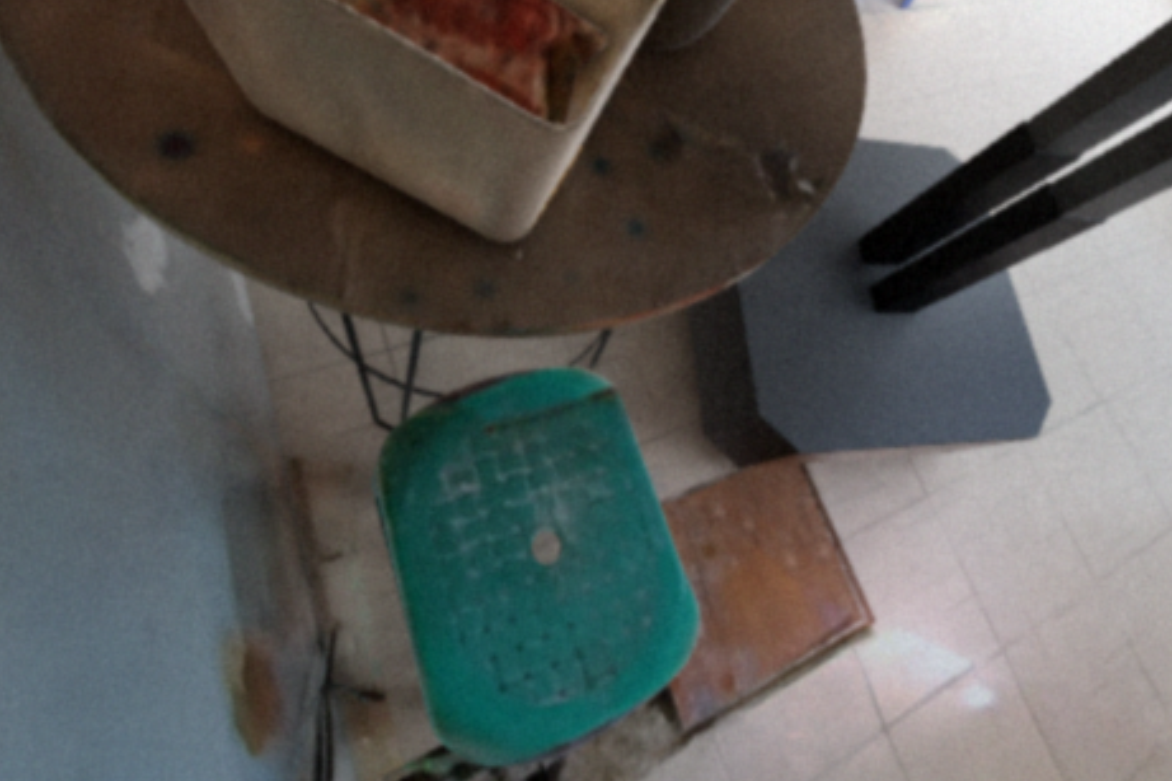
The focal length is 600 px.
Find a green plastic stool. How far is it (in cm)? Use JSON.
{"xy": [466, 459], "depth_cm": 56.4}
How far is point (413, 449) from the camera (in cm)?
55.7
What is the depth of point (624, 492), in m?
0.593
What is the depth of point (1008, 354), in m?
1.105
